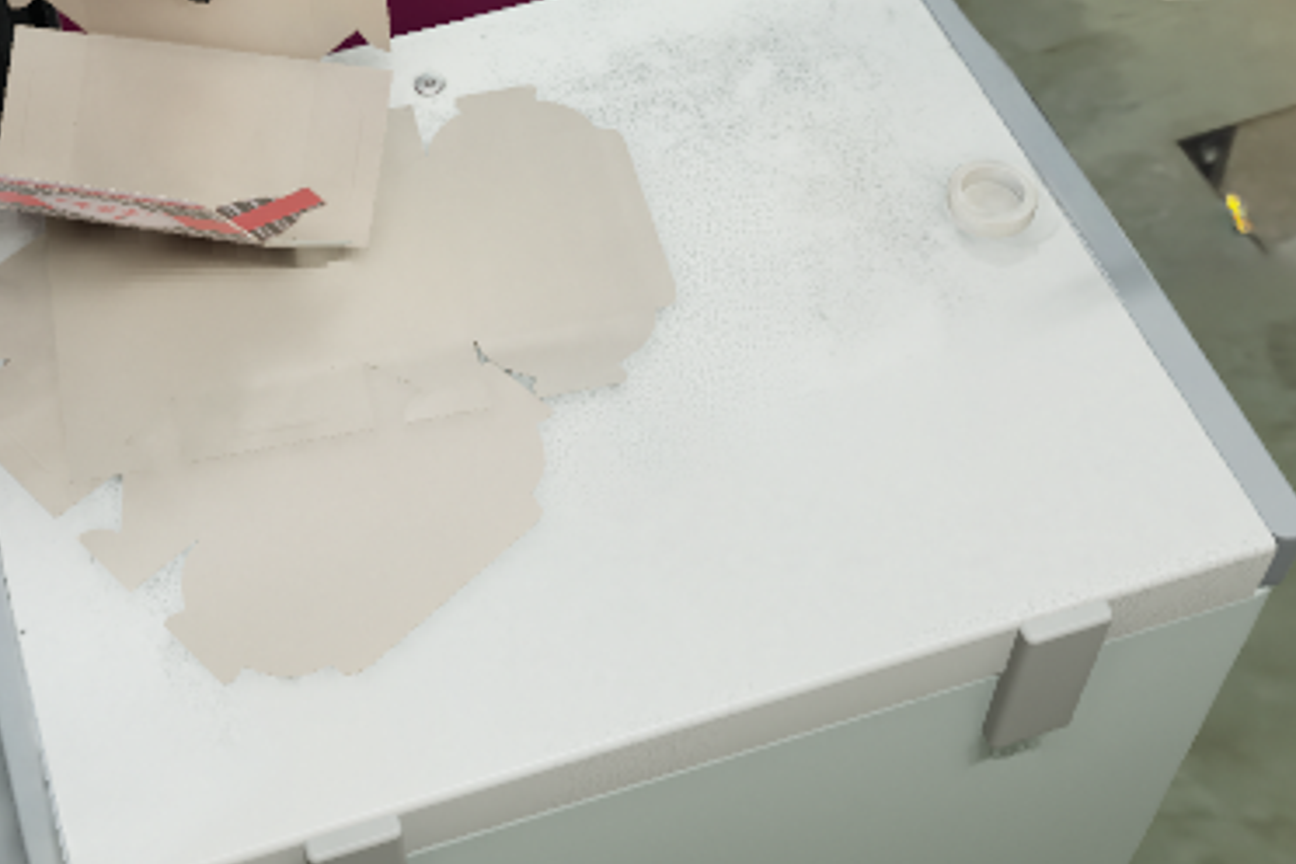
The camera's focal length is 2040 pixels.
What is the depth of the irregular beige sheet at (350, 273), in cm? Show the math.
Physical size ≈ 43.6 cm
Edges: (56, 327), (652, 219)
Size in pixels = sqrt((652 - 56)^2 + (327 - 219)^2) = 606 px
Depth = focal length * physical size / size in pixels = 2040 * 43.6 / 606 = 146.8 cm
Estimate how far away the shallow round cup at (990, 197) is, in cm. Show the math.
Physical size ≈ 6.0 cm
Edges: (948, 187), (1034, 209)
Size in pixels = sqrt((1034 - 948)^2 + (209 - 187)^2) = 89 px
Depth = focal length * physical size / size in pixels = 2040 * 6.0 / 89 = 137.5 cm
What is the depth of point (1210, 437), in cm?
132.9
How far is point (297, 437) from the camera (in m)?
1.382
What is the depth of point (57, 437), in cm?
140.0
